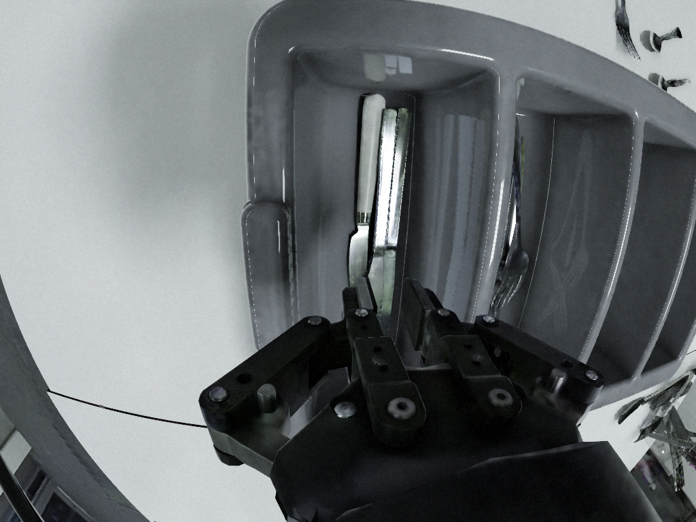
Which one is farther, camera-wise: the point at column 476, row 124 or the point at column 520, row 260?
point at column 520, row 260
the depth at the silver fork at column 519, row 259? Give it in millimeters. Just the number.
249
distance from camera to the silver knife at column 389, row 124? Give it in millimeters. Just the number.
220
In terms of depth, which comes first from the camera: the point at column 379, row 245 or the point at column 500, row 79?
point at column 500, row 79
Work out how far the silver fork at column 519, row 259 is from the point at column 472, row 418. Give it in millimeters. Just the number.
220
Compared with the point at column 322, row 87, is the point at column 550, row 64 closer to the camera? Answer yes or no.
yes
